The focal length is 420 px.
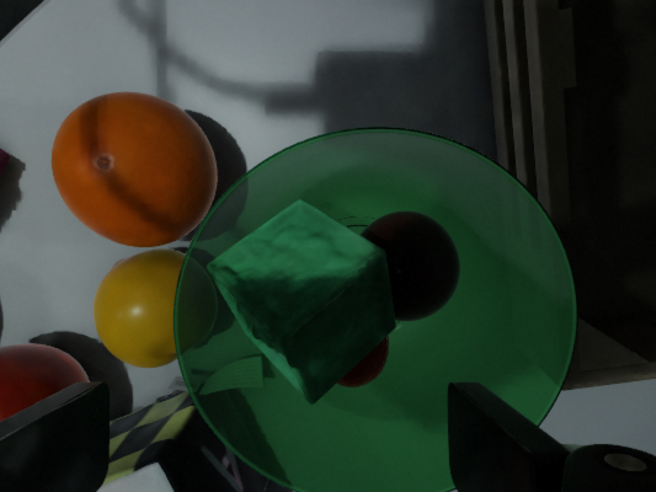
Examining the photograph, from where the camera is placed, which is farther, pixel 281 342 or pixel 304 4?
pixel 304 4

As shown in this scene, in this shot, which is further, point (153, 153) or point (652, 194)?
point (652, 194)

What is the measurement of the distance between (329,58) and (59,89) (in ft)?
0.48

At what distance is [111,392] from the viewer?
0.26 m

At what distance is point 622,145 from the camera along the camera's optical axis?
0.23m

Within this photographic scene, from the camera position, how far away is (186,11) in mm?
217

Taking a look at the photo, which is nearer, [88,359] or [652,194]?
[652,194]

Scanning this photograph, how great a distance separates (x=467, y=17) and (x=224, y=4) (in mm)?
124

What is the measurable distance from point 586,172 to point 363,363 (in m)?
0.15

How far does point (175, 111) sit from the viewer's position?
18.3 cm

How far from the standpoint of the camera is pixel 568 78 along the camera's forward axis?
0.17m

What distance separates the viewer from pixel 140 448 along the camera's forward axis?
19.4 cm

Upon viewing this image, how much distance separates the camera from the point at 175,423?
205mm

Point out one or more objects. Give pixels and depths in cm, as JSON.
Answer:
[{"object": "orange fruit", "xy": [144, 196], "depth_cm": 16.9}, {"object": "green block", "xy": [325, 316], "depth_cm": 16.1}]

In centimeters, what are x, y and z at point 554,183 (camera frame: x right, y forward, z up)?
(9.5, 18.1, 2.6)

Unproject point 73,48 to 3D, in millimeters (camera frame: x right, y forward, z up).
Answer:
(-136, 220, 105)

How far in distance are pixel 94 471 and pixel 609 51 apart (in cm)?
27.2

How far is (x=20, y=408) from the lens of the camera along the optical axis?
190mm
